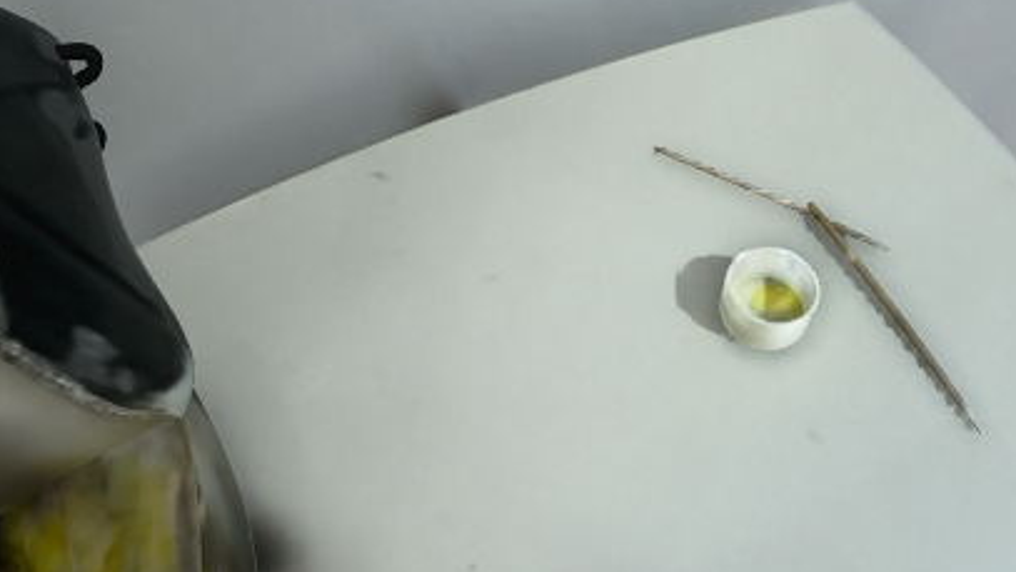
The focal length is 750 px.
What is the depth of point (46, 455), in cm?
18.5
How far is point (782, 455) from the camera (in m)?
0.226
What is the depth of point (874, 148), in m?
0.291
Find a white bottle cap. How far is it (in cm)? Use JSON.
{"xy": [765, 295], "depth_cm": 25.3}
